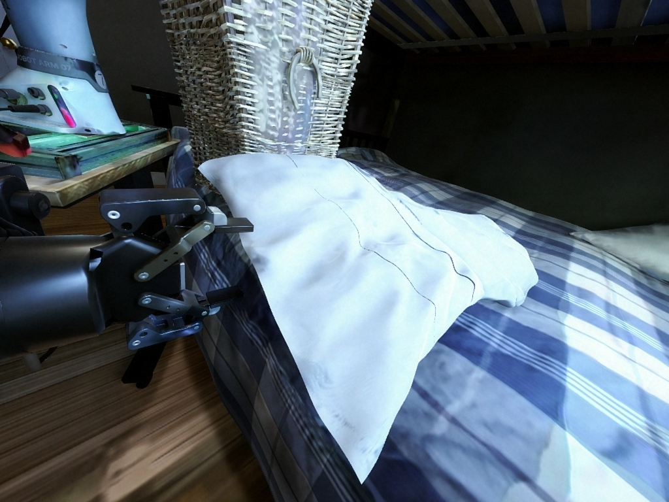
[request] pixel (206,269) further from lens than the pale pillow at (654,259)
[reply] No
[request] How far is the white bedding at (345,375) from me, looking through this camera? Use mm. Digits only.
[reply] 172
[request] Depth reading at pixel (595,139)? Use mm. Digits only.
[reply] 1103
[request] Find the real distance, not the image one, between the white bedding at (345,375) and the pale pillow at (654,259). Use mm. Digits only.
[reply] 1198
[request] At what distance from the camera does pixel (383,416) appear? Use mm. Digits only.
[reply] 153
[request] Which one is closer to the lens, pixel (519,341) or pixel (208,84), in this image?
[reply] pixel (519,341)
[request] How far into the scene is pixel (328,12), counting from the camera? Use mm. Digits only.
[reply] 404
